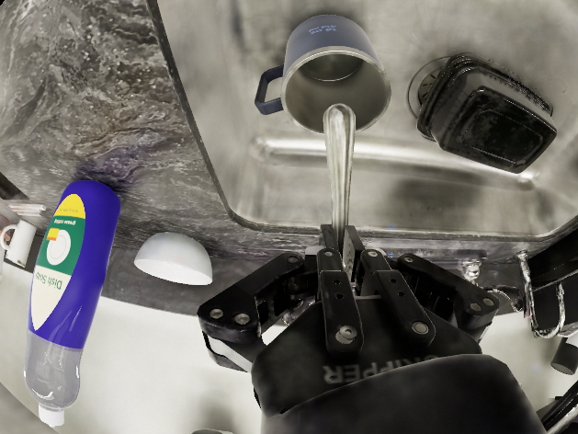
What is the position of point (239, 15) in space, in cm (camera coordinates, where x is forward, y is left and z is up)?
(19.5, 5.1, 20.1)

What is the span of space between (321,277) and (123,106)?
0.558 feet

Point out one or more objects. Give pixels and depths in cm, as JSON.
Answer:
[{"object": "white mug", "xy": [22, 243], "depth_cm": 33.7}, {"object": "black container", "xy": [509, 130], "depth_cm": 22.6}, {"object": "dark blue mug", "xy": [326, 46], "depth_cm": 15.3}, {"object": "white bowl", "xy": [164, 254], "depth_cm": 28.3}, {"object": "knife", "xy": [336, 114], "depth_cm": 15.9}, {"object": "blue dish soap bottle", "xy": [75, 292], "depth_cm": 16.9}]

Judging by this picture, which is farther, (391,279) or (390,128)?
(390,128)

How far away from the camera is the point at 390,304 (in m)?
0.085

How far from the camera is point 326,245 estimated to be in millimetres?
139

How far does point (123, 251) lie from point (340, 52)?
490 mm

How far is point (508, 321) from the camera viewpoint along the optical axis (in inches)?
13.67

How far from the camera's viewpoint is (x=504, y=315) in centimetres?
35.4

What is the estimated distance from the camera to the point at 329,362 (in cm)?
6.7

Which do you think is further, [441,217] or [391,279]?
[441,217]

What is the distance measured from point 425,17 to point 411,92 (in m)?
0.107

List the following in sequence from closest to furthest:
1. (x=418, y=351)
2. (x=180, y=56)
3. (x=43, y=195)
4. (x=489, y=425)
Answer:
(x=489, y=425) → (x=418, y=351) → (x=180, y=56) → (x=43, y=195)

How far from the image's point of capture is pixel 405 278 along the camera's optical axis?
4.62 inches

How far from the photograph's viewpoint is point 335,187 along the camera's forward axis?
164 millimetres

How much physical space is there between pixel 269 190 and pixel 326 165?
0.090 metres

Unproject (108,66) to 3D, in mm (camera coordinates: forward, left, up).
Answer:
(111, 113, 94)

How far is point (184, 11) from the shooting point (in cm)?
12.5
